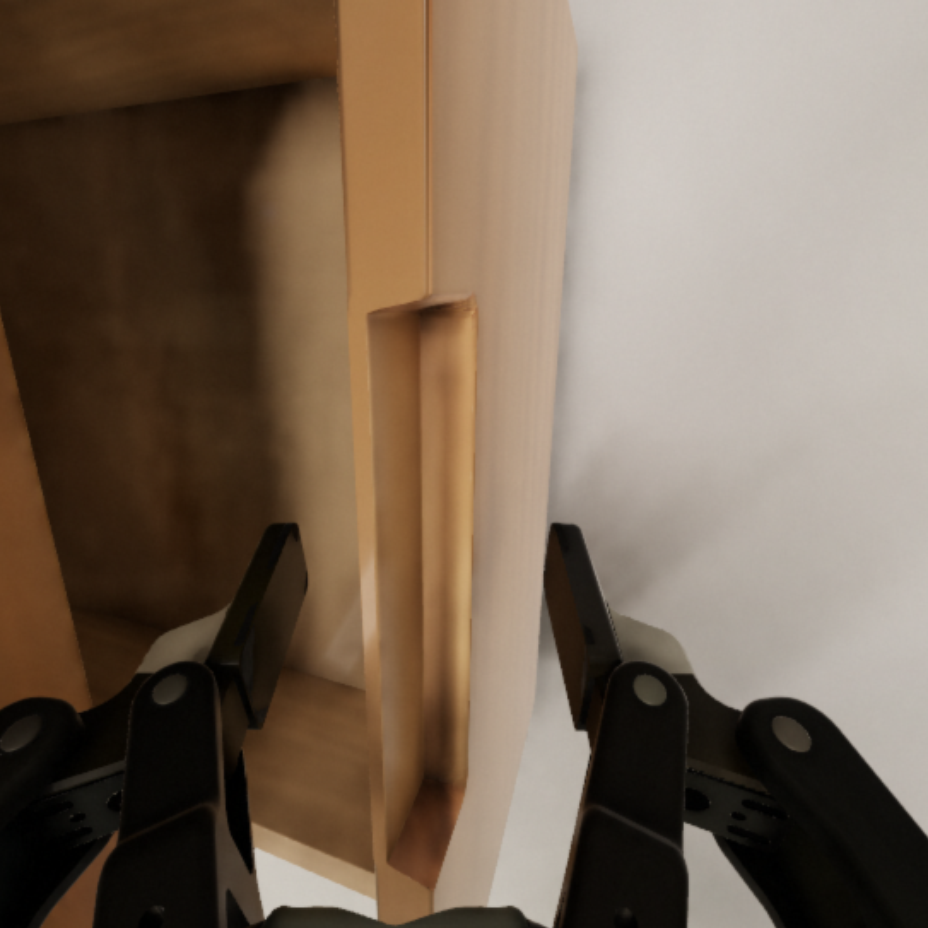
<question>In this wrist-cam shot, should you move up or down to point straight at the spot at pixel (624, 257)?
a: down
b: up</question>
<answer>b: up</answer>
<question>To aim straight at the spot at pixel (506, 269), how far up or down in the gripper's frame should the gripper travel?
a: 6.4 cm up
b: 6.4 cm down</question>
<answer>a: 6.4 cm up</answer>
<question>Checking alignment with the spot at pixel (713, 246): does the arm go left or right?
a: right
b: left</question>
<answer>a: right</answer>
<question>What's the vertical misalignment between the gripper heading and the spot at pixel (713, 246), seen in the wrist cam?
a: 5.4 cm down
b: 5.4 cm up</question>
<answer>b: 5.4 cm up</answer>
<question>The spot at pixel (506, 269) sideways from the fingers: how far?</question>
<answer>1.9 cm to the right</answer>
<question>Sideways, where's the spot at pixel (624, 257) compared to the fingertips?
a: 8.3 cm to the left
b: 8.3 cm to the right</question>
<answer>b: 8.3 cm to the right</answer>
